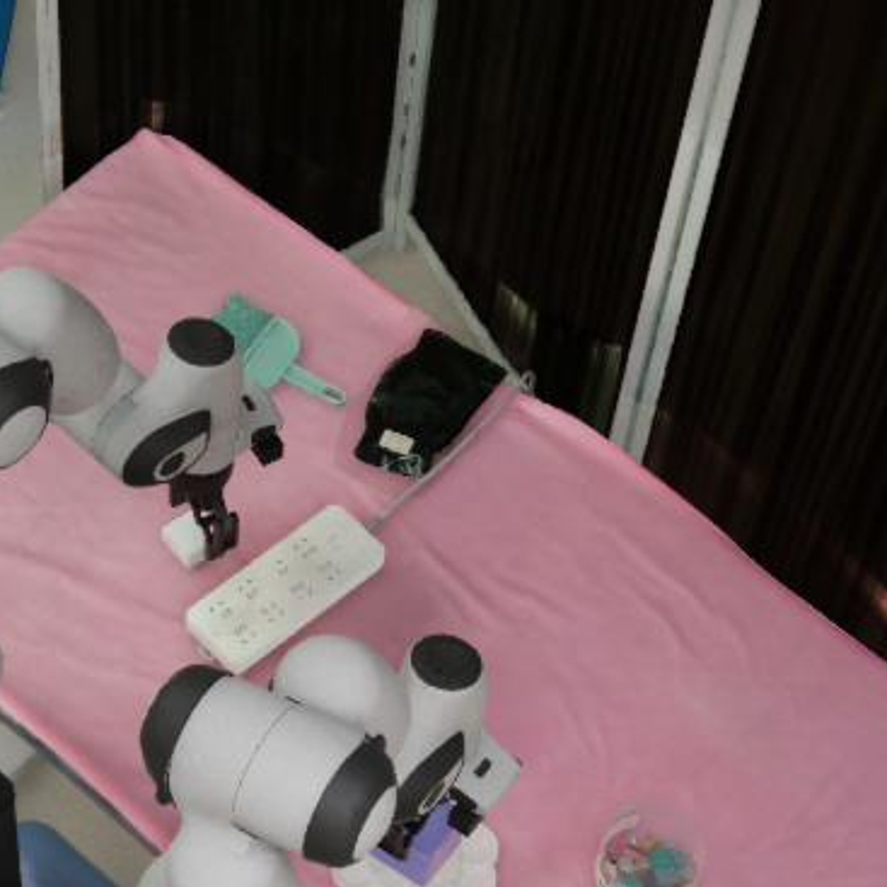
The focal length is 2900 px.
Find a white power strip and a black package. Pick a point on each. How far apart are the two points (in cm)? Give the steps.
White power strip: at (228, 619), depth ≈ 317.3 cm
Black package: at (465, 368), depth ≈ 341.0 cm
Difference in the image plane ≈ 39.3 cm
Depth difference = 341.0 - 317.3 = 23.7 cm
Total distance = sqrt(difference in the image plane^2 + depth difference^2) = sqrt(39.3^2 + 23.7^2) = 45.9 cm
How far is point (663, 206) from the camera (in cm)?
370.2
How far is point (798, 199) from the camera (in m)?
3.474
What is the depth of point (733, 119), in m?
3.506
